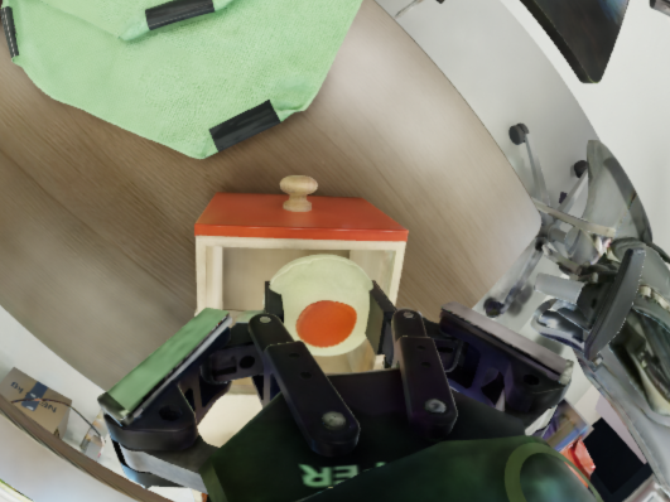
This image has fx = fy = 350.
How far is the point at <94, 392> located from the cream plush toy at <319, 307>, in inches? 58.0in
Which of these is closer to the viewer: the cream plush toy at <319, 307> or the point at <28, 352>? the cream plush toy at <319, 307>
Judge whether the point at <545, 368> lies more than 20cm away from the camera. No.
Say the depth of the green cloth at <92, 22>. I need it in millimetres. It's about 173mm away.
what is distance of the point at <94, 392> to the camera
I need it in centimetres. The camera is 111.0cm from the point at <94, 392>.
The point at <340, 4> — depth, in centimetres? 21.3cm.
